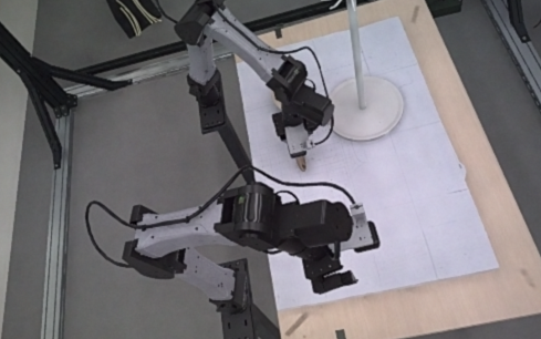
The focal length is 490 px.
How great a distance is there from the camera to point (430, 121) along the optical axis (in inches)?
51.38

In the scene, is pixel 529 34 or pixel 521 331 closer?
pixel 521 331

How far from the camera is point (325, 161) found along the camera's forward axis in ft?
4.31

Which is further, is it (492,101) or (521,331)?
(492,101)

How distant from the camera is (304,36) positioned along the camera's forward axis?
1.56m

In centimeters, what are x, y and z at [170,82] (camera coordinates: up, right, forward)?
(43.6, -50.1, 246.8)

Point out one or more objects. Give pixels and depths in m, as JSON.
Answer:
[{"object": "white utensil stand", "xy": [367, 115], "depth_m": 1.340}]

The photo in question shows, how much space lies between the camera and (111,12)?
283.6 cm

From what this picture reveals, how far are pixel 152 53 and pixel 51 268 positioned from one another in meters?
1.18

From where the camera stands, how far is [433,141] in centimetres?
127.6

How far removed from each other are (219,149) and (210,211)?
4.979 ft

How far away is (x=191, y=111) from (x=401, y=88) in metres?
1.22

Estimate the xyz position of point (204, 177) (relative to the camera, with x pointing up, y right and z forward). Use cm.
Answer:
(-3.6, -29.2, 215.2)

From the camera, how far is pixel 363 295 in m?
1.13

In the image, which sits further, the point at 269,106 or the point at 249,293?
the point at 269,106

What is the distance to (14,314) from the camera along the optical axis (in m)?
2.03

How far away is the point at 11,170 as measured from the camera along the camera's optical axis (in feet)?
7.98

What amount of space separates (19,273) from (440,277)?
1823mm
